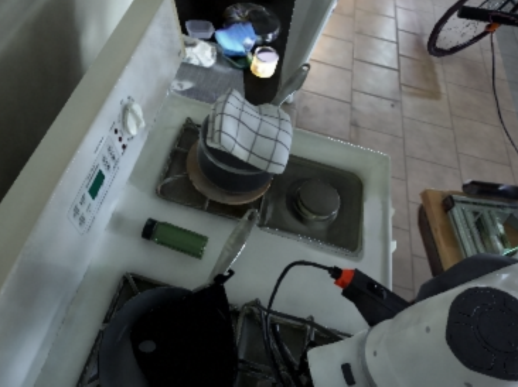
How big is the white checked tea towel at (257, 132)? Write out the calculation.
Physical size ≈ 15.7 cm
Opposite edges: (209, 113), (290, 146)
Size in the image = √((290 - 209)² + (146 - 113)²) = 87 px
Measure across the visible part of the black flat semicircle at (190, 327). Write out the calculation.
Physical size ≈ 15.9 cm
Opposite edges: (131, 327), (233, 327)
Size in the image = 233 - 131 = 102 px
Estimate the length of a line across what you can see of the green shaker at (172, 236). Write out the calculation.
Physical size ≈ 9.8 cm
Opposite edges: (154, 230), (205, 248)
Size in the image = √((205 - 154)² + (248 - 230)²) = 54 px
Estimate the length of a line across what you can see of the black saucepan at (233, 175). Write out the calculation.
Physical size ≈ 13.7 cm
Opposite edges: (196, 159), (261, 187)
Size in the image = √((261 - 196)² + (187 - 159)²) = 71 px
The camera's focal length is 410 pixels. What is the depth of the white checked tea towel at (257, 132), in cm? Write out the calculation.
Depth = focal length · physical size / size in the image = 410 · 15.7 / 87 = 74.0 cm
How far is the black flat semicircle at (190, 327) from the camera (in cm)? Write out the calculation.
Depth = focal length · physical size / size in the image = 410 · 15.9 / 102 = 63.9 cm
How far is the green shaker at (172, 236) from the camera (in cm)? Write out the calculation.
Depth = focal length · physical size / size in the image = 410 · 9.8 / 54 = 74.4 cm
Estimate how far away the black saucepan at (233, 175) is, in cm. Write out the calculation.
Depth = focal length · physical size / size in the image = 410 · 13.7 / 71 = 79.1 cm
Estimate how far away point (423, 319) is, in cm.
33.9
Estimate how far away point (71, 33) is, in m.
0.922
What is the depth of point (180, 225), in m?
0.821
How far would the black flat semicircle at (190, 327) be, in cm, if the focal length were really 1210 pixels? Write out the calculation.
Depth = focal length · physical size / size in the image = 1210 · 15.9 / 102 = 188.6 cm
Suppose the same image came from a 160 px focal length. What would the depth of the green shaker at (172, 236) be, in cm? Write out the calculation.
Depth = focal length · physical size / size in the image = 160 · 9.8 / 54 = 29.0 cm
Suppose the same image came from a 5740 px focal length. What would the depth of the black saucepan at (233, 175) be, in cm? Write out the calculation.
Depth = focal length · physical size / size in the image = 5740 · 13.7 / 71 = 1107.6 cm
